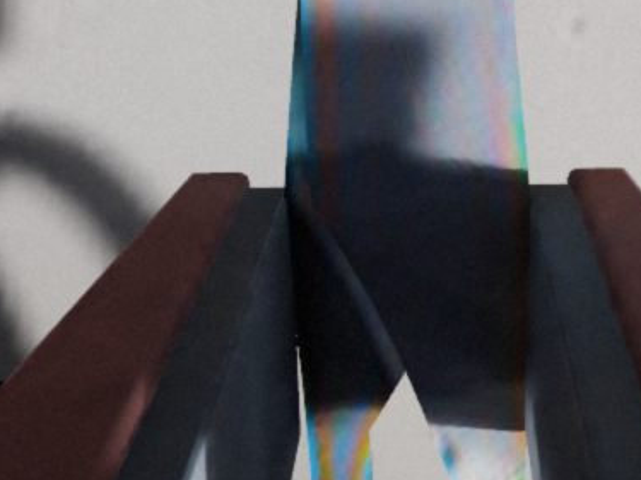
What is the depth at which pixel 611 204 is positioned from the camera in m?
0.10

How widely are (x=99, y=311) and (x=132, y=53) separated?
0.15 m

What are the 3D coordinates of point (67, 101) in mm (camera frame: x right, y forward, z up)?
(-38, 232, 21)

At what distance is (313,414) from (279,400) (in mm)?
18

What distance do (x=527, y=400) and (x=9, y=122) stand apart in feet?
0.47

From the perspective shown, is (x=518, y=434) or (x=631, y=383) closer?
(x=631, y=383)

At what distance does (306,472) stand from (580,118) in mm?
83

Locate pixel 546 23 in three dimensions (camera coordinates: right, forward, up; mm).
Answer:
(33, 221, 32)

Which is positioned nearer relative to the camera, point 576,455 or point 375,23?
point 576,455

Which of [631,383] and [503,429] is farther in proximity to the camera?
[503,429]

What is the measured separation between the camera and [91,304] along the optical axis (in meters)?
0.08

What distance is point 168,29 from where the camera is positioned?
0.23m

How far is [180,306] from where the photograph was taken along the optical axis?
82mm

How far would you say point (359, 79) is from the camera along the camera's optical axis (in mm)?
99

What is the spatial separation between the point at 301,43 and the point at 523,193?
1.8 cm

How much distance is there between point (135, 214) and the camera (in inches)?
9.54

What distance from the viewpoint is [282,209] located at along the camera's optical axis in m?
0.10

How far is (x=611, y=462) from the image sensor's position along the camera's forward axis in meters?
0.06

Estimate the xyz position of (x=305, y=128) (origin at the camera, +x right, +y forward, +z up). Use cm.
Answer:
(-0.1, 10.3, 0.7)

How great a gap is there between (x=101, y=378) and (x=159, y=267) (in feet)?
0.06

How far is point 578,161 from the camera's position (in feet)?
0.77
